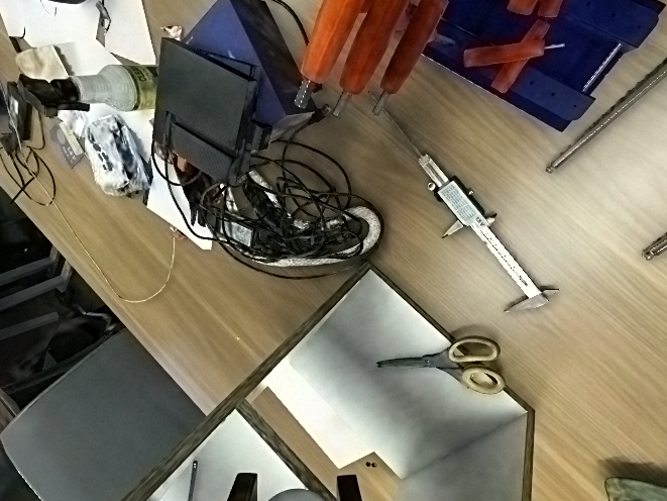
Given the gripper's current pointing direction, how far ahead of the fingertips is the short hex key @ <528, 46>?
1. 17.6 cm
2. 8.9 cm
1. 17.6 cm
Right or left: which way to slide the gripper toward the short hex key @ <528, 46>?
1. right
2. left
1. right
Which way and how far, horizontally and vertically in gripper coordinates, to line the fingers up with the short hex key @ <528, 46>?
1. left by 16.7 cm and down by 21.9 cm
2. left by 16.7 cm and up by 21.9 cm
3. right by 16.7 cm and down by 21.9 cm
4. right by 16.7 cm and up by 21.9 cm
4. right by 16.7 cm and up by 21.9 cm
